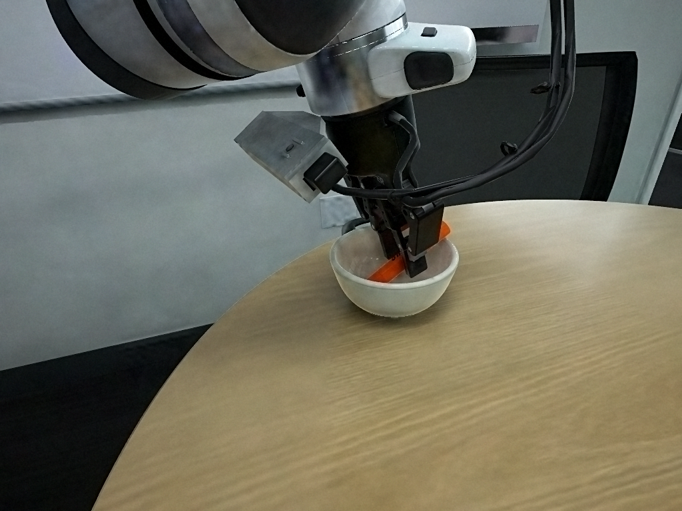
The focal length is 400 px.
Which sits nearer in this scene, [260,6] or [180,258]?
[260,6]

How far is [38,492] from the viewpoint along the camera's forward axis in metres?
1.01

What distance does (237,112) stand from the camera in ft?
3.62

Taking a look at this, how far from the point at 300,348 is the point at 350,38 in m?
0.27

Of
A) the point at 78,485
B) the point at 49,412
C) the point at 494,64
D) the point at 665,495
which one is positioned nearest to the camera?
the point at 665,495

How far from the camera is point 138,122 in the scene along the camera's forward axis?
3.415ft

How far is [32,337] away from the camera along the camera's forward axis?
1.22 meters

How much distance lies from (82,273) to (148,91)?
1137mm

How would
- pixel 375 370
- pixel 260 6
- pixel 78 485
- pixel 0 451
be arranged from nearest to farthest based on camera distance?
pixel 260 6 → pixel 375 370 → pixel 78 485 → pixel 0 451

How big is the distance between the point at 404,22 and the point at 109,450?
50.80 inches

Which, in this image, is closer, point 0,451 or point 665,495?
point 665,495

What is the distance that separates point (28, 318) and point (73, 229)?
332mm

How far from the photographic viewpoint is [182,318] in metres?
1.35

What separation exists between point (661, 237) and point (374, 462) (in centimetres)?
51.3

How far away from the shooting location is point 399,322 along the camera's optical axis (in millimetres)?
407

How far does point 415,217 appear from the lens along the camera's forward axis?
1.033 feet

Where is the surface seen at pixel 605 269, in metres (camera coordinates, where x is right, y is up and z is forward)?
(0.317, -0.016, 0.476)

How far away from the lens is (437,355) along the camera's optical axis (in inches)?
14.35

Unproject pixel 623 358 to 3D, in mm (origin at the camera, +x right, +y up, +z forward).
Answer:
(250, -92, 351)

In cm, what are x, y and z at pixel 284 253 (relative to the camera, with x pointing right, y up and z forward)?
(-19.5, 0.6, 135.8)

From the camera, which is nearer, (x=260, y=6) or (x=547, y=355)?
(x=260, y=6)

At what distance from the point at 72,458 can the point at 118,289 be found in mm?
479

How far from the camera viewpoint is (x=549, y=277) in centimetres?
46.5
